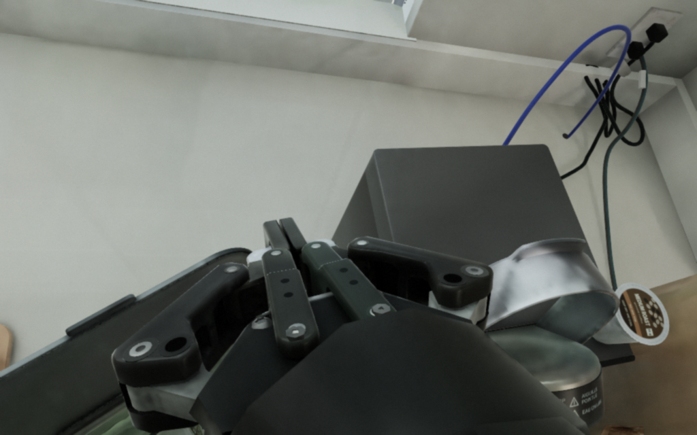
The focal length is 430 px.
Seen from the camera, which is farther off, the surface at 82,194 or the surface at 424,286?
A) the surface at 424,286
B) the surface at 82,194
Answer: B
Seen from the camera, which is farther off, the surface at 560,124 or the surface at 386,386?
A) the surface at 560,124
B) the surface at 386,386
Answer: A
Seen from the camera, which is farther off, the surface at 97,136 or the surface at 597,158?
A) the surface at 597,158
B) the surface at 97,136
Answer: A
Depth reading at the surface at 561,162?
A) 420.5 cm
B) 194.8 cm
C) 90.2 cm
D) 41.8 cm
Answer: C
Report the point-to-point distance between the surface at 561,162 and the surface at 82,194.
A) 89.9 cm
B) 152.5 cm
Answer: A
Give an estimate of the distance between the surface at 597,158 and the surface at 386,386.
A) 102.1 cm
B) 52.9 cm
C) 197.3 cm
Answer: A
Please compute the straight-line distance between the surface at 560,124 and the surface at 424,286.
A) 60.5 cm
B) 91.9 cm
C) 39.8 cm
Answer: B
